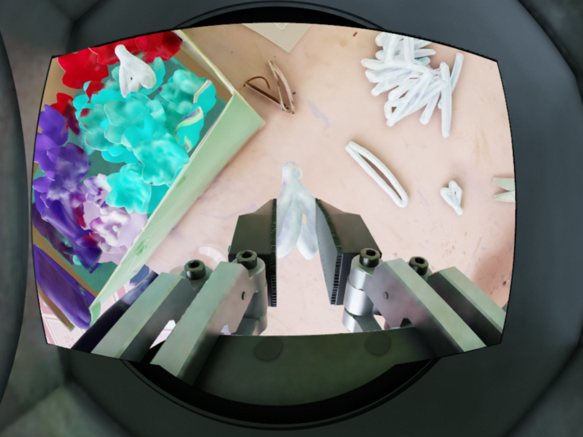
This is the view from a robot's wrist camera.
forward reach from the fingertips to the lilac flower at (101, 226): 0.042 meters.
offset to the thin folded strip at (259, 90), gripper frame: Left by 0.027 meters / up by 0.055 meters / forward by 0.178 meters.
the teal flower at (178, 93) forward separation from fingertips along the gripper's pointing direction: 0.055 meters.
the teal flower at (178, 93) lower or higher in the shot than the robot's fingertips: Higher.
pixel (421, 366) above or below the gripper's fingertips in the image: Below.
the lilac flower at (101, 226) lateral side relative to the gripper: Left.
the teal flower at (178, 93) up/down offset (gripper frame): Up by 0.055 meters.
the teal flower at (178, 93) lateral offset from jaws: Left by 0.071 meters.
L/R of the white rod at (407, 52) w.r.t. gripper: Right.
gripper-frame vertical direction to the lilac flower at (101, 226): Down.
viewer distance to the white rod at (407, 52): 0.232 meters.
